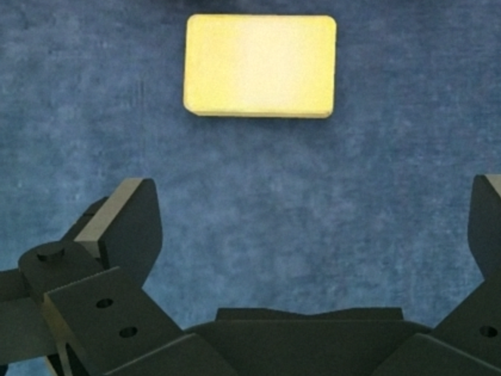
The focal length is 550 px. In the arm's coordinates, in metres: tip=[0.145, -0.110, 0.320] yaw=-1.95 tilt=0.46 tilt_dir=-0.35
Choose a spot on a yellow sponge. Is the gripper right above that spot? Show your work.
Yellow sponge: pixel (217, 69)
Where the gripper would land: (323, 208)
Offset right in the picture ≈ -0.079 m
Offset up in the picture ≈ 0.103 m
Picture right, in the arm's axes = (cos(yaw), sin(yaw)) = (cos(-1.95), sin(-1.95)) = (-0.370, -0.929)
Picture up, in the arm's axes = (-sin(yaw), cos(yaw)) = (0.929, -0.370)
Move = offset right · picture right + offset up · picture up = -0.079 · (-0.370, -0.929) + 0.103 · (0.929, -0.370) = (0.125, 0.035) m
Target = tip + move = (0.145, -0.110) + (0.125, 0.035) = (0.270, -0.075) m
Length of the move = √(0.125² + 0.035²) = 0.130 m
Lined up (within 0.02 m)? 0.130 ≥ 0.02, so no
